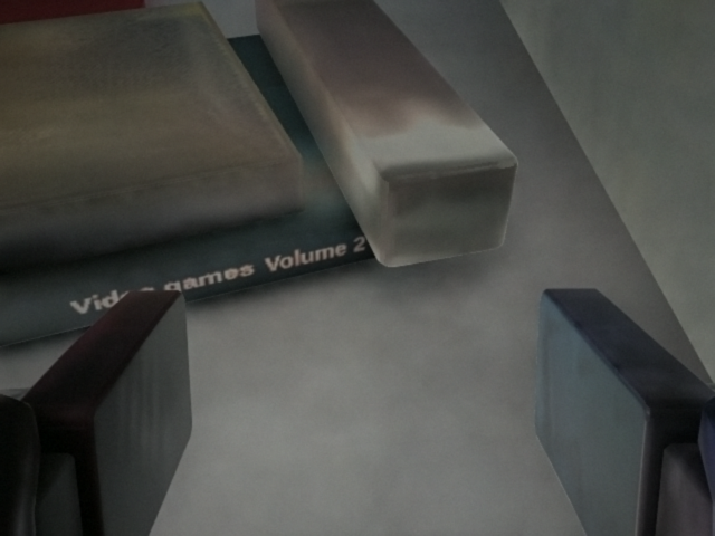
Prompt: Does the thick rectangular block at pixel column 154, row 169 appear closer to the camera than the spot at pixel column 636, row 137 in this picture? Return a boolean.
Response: true

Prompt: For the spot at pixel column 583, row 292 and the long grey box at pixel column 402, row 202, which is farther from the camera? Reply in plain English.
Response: Checking the spot at pixel column 583, row 292 against the long grey box at pixel column 402, row 202, the farther from the camera turns out to be the long grey box at pixel column 402, row 202.

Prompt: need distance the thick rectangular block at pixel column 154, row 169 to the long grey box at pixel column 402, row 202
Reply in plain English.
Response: Measured point to point, the thick rectangular block at pixel column 154, row 169 and the long grey box at pixel column 402, row 202 are 0.063 m apart.

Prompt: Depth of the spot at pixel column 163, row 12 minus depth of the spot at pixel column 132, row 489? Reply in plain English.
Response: The spot at pixel column 163, row 12 sits deeper in the scene than the spot at pixel column 132, row 489, by 0.188 m.

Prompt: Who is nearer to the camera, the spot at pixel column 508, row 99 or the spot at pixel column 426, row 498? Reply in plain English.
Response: Depth-wise, of the spot at pixel column 508, row 99 and the spot at pixel column 426, row 498, the nearer is the spot at pixel column 426, row 498.

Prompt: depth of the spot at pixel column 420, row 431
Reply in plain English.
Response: Looking through the camera, the spot at pixel column 420, row 431 is about 0.159 m away.

